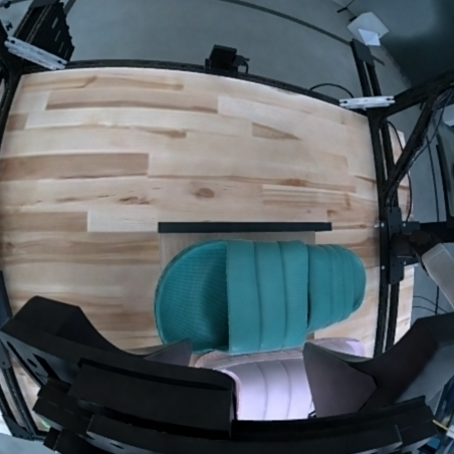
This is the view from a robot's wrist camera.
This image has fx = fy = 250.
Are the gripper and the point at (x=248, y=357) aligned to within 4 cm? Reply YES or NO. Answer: NO.
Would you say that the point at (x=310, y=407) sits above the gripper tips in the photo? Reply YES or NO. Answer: NO.
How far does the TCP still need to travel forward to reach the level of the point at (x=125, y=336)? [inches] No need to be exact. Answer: Approximately 5 in.
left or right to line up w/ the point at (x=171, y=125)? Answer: Left.
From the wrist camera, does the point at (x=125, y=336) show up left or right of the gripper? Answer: Left.
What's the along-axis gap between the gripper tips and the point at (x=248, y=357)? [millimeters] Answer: Approximately 53 mm.
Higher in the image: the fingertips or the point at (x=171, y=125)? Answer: The point at (x=171, y=125).
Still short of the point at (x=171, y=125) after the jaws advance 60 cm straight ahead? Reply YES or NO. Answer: NO.
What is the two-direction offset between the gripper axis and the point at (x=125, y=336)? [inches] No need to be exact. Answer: Left: 8 in / down: 7 in.
